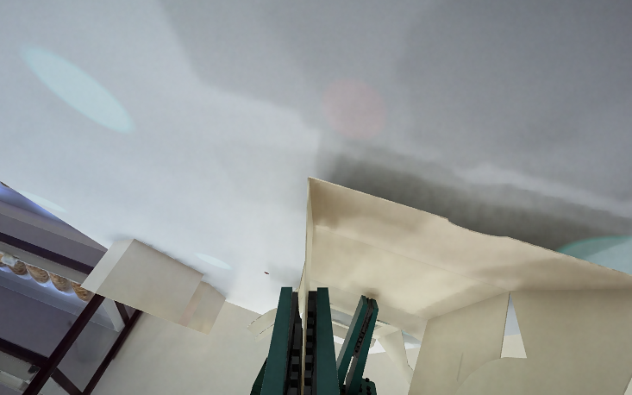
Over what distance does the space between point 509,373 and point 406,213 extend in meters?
0.09

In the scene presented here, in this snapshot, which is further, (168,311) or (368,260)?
(168,311)

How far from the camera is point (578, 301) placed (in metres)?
0.12

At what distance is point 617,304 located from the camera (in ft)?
0.33

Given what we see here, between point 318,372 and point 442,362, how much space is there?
16.6 cm

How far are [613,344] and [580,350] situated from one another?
11 mm

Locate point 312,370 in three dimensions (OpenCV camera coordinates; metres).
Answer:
(-0.001, 0.051, 0.083)

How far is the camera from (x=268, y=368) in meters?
0.08

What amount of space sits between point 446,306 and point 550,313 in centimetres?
10.3

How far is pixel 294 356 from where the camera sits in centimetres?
8.6

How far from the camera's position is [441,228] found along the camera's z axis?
0.11m

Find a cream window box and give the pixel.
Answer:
(155, 286)

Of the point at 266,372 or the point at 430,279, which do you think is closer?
the point at 266,372

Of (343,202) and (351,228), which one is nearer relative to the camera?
(343,202)

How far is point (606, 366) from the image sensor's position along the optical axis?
0.295 feet

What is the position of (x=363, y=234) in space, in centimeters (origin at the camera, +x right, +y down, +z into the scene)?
(2.6, 2.0, 15.4)

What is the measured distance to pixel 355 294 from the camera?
0.28 m

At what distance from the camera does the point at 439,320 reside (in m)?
0.24
